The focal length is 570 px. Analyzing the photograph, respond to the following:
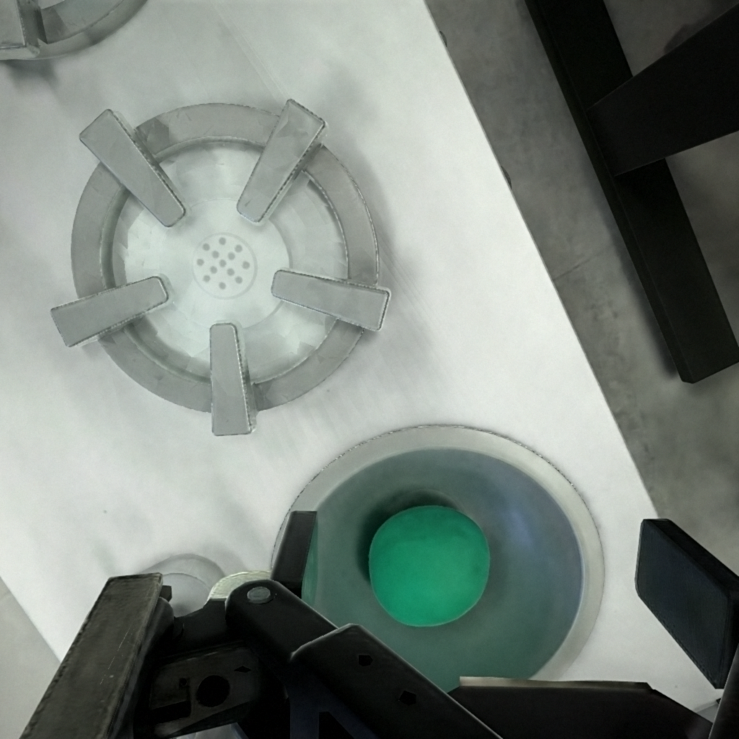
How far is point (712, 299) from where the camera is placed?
2.187ft

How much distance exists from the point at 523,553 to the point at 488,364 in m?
0.128

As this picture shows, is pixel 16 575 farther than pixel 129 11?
Yes

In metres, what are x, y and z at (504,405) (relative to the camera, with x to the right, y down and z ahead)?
(0.063, 0.017, 0.267)

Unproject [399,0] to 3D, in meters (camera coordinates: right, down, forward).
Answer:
(0.012, -0.152, 0.234)

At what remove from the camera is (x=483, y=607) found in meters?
0.333

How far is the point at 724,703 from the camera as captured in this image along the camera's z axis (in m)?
0.077

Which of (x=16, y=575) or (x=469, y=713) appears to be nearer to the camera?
(x=469, y=713)

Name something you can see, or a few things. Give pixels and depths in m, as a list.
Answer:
- green ball (448,578): 0.287 m

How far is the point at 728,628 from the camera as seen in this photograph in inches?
4.51

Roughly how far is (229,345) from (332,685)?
0.572ft

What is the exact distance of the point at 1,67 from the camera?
0.782 feet

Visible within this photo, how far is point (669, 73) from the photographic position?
468 millimetres

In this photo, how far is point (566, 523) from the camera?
11.09 inches

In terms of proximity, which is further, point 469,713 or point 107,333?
point 107,333

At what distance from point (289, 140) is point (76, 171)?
100 millimetres

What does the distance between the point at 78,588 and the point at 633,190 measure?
2.134 ft

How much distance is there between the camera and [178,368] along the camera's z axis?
25.9cm
